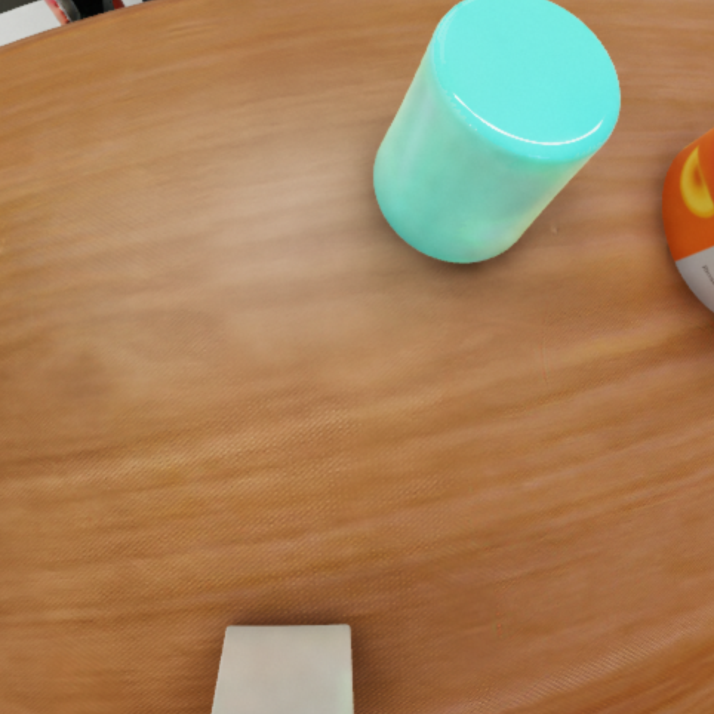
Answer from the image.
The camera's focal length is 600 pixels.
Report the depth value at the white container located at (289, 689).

~120 millimeters.

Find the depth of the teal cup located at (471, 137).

~104 millimeters.

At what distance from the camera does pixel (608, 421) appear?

~168 millimeters.

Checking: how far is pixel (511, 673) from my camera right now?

~161 millimeters.

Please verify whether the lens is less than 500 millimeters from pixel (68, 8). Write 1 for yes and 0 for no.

1

